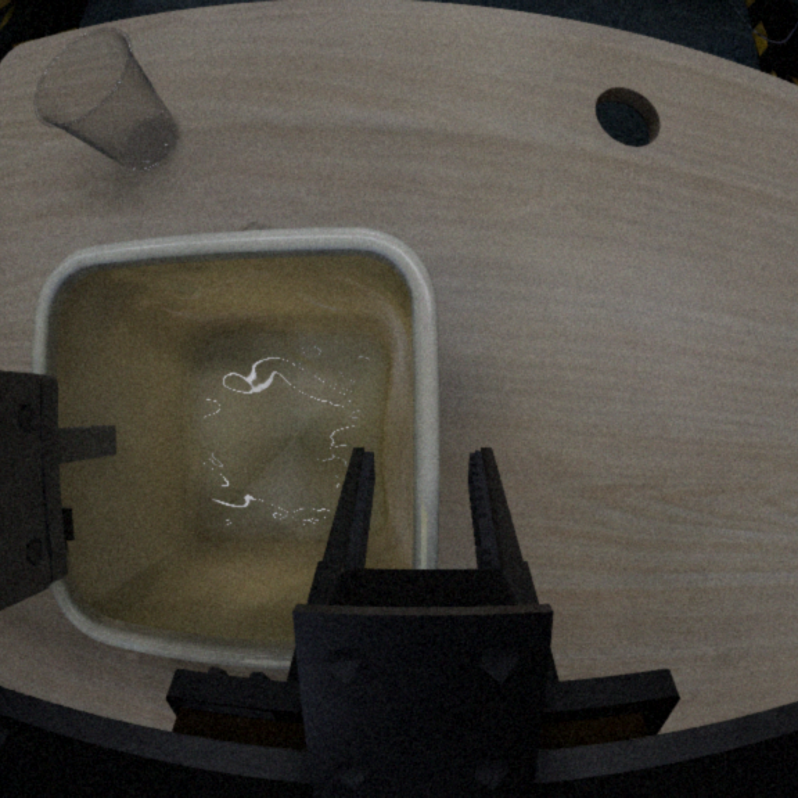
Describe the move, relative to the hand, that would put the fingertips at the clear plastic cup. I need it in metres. Go 0.174 m to the left, 0.129 m up and 0.160 m forward.
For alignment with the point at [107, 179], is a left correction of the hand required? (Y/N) Y.
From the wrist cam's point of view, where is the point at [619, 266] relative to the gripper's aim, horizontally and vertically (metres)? Approximately 0.127 m to the right and 0.024 m up.
